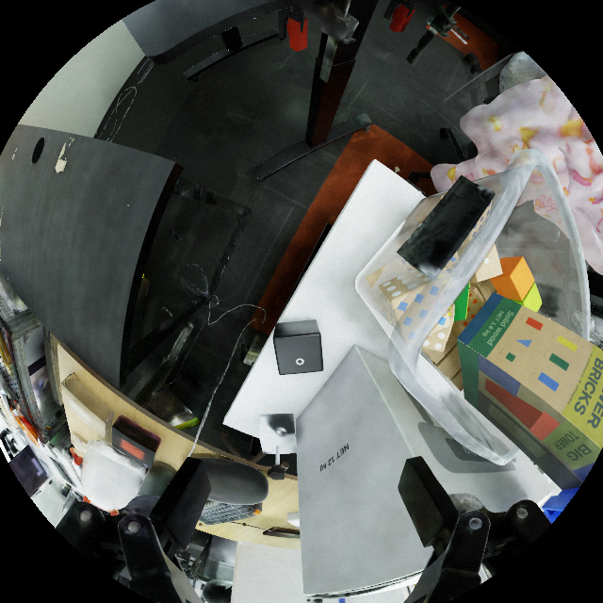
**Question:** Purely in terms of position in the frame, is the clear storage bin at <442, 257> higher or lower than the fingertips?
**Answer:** higher

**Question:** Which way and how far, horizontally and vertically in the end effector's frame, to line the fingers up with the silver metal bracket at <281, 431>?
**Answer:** left: 4.4 centimetres, down: 22.0 centimetres

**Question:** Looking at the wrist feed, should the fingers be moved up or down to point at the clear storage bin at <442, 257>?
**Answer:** up

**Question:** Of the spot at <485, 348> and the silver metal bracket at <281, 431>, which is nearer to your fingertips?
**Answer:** the spot at <485, 348>

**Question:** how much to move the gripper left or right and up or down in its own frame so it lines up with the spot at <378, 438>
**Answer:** right: 9.4 centimetres, down: 10.6 centimetres

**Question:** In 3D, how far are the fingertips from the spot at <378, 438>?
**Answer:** approx. 20.3 centimetres

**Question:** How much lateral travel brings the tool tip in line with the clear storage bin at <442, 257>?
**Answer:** right: 11.5 centimetres

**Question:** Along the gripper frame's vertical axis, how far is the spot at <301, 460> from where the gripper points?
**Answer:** down: 24.2 centimetres

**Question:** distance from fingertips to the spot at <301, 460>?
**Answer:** approx. 35.4 centimetres

